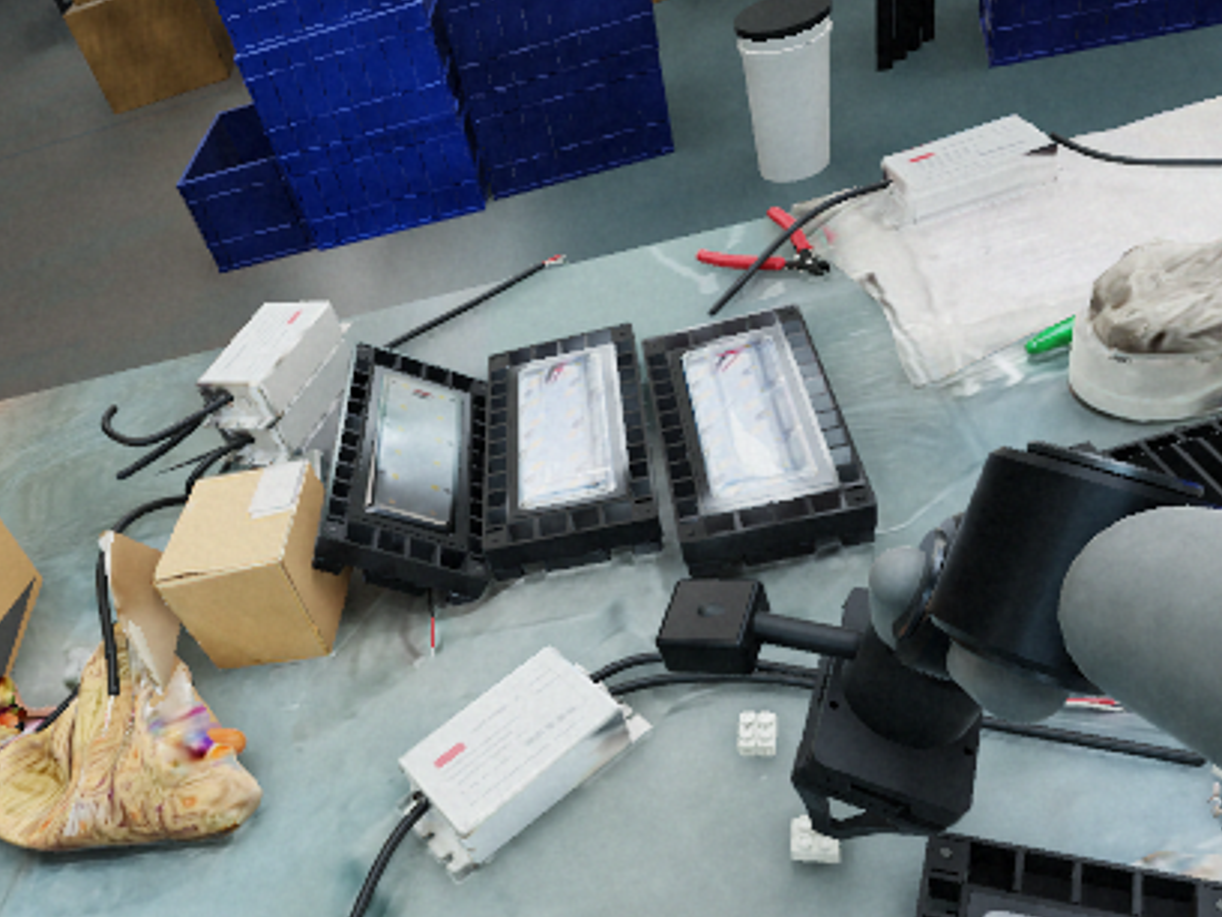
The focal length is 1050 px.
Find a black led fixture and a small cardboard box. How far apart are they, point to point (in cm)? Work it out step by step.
Black led fixture: at (552, 501), depth ≈ 76.8 cm
Small cardboard box: at (253, 549), depth ≈ 73.1 cm
Difference across the image ≈ 21.5 cm
Depth difference = 76.8 - 73.1 = 3.7 cm
Straight-line distance = √(difference across the image² + depth difference²) = √(21.5² + 3.7²) = 21.8 cm
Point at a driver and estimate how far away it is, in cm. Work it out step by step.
Location: (244, 379)
Edge pixels: (146, 446), (338, 318)
Size in pixels = √((338 - 146)² + (446 - 318)²) = 231 px
True size ≈ 20.7 cm
Distance = focal length · true size / size in pixels = 1050 · 20.7 / 231 = 94.1 cm
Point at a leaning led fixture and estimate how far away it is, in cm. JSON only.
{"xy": [411, 415], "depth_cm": 85.9}
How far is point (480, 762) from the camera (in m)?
0.629
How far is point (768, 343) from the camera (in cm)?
82.0
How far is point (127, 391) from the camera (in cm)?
117.3
